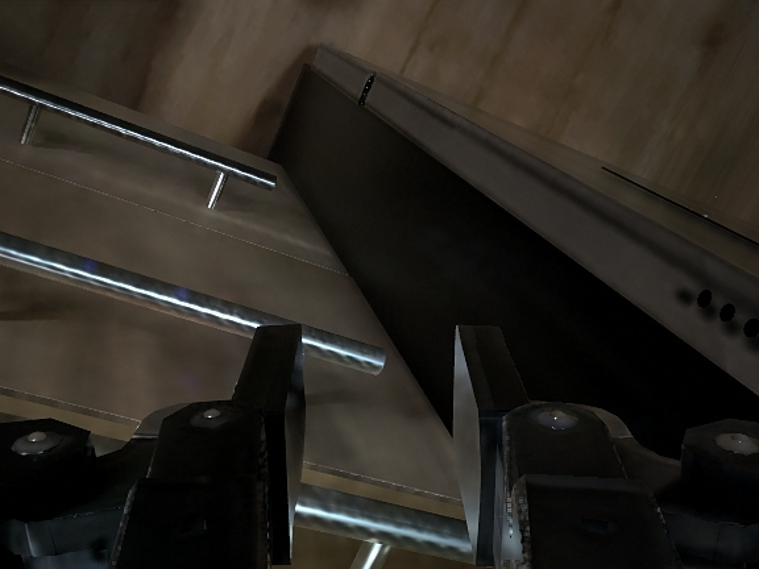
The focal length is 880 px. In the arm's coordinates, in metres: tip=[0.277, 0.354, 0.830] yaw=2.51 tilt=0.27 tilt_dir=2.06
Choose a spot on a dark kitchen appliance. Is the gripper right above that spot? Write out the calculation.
Dark kitchen appliance: pixel (706, 266)
Going straight down, the gripper lands at: (168, 5)
Error right in the image ~ 0.150 m
Error up in the image ~ -0.037 m
Image right, in the arm's axes = (cos(yaw), sin(yaw)) = (cos(2.51), sin(2.51)) = (-0.807, 0.590)
Image up, in the arm's axes = (-sin(yaw), cos(yaw)) = (-0.590, -0.807)
Move = error right * image right + error up * image up = 0.150 * (-0.807, 0.590) + (-0.037) * (-0.590, -0.807) = (-0.099, 0.118) m
Goal = tip + move = (0.277, 0.354) + (-0.099, 0.118) = (0.178, 0.472) m
Distance to move = sqrt((-0.099)**2 + 0.118**2) = 0.154 m
Lined up (within 0.02 m)? 0.154 >= 0.02, so no
